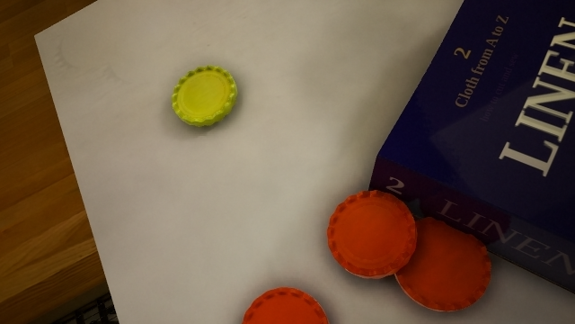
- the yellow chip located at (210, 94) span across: 3.2 cm
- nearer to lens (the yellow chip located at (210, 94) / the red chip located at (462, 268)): the red chip
